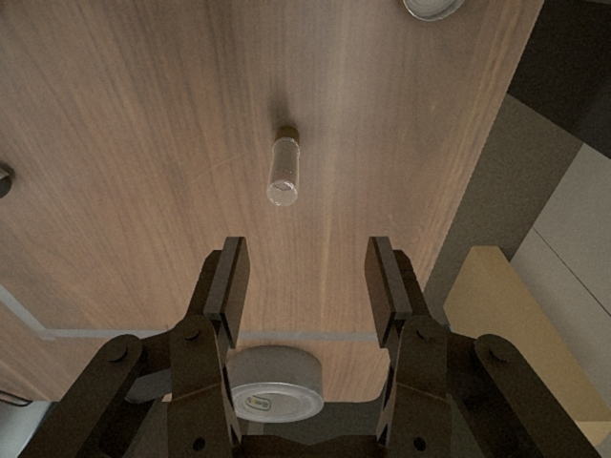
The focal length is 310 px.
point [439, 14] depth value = 0.172 metres.
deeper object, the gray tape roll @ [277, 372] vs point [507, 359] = The gray tape roll @ [277, 372].
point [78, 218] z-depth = 0.272 metres.
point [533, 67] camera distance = 0.492 metres.
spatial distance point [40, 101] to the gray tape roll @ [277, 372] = 0.348 metres.
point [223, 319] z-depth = 0.097 metres.
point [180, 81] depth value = 0.199 metres.
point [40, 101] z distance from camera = 0.207 metres.
